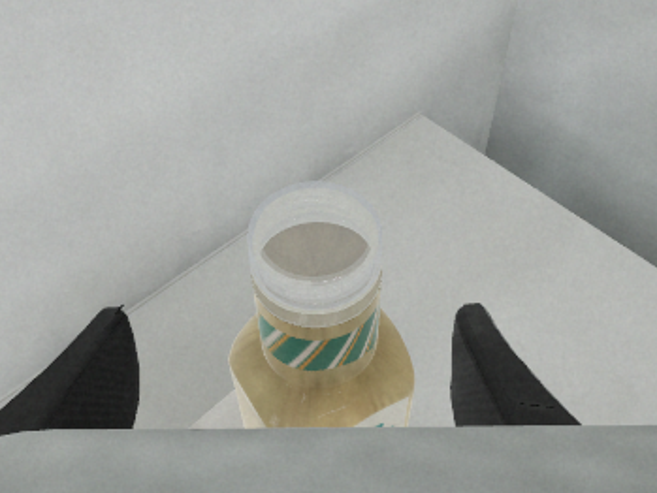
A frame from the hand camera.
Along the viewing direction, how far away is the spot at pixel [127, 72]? About 456 millimeters.
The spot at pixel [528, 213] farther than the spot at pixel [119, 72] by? About 215 millimeters.
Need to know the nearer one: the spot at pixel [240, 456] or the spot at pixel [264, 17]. The spot at pixel [240, 456].
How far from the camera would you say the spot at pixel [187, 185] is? About 561 millimeters.
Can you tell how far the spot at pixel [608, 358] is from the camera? About 572 millimeters.
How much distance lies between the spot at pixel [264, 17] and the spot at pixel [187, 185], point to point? About 142 millimeters.
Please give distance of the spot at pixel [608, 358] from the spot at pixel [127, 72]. About 422 millimeters.
